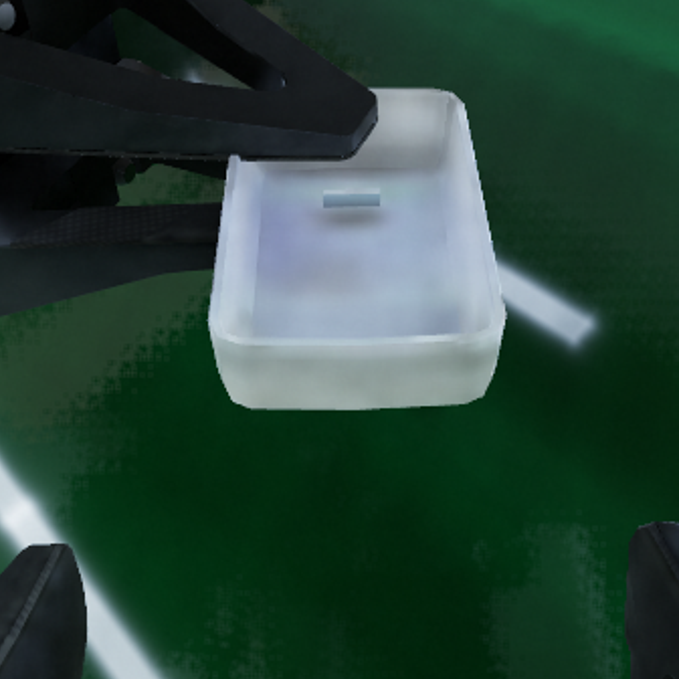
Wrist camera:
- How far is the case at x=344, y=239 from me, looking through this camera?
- From where the picture was taken, the case at x=344, y=239 is about 15.0 centimeters away.
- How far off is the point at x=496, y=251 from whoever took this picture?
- The point at x=496, y=251 is at a depth of 27.5 centimeters.
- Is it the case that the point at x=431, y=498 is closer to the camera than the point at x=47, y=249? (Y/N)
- N
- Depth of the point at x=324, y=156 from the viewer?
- From where the picture was taken, the point at x=324, y=156 is about 14.0 centimeters away.
